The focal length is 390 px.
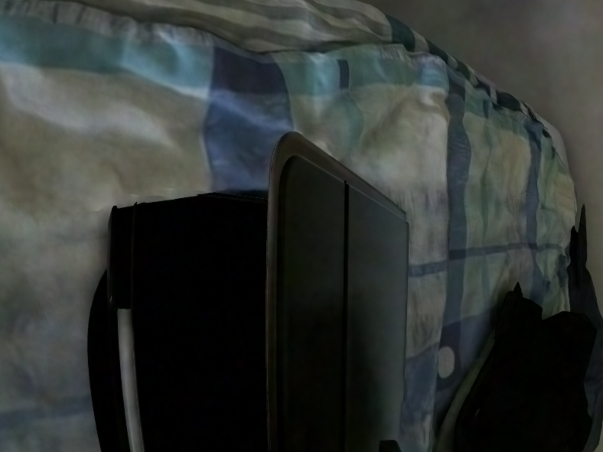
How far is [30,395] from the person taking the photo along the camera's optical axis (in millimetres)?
142

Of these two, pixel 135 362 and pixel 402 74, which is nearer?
pixel 135 362

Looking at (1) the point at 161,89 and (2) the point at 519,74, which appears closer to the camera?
(1) the point at 161,89

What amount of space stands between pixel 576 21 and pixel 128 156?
1.28 meters

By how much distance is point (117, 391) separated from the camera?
6.65 inches

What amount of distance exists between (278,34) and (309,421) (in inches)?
9.33

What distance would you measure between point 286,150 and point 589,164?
1166 mm

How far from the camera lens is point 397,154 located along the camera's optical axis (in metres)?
0.32

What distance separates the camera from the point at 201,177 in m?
0.20

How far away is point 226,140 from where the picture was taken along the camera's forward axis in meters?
0.21

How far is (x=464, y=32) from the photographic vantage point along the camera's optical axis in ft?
3.79

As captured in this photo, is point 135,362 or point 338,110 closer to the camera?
point 135,362

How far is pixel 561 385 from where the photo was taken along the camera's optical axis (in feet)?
1.41

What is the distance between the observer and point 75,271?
6.49 inches

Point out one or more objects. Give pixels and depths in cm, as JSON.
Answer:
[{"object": "black clothing", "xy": [550, 356], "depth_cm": 47.3}]

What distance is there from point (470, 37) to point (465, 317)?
112.8 cm

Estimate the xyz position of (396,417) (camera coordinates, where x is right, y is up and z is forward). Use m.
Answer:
(0.072, -0.150, 0.270)

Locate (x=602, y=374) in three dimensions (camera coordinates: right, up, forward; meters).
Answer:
(0.683, -0.342, 0.647)
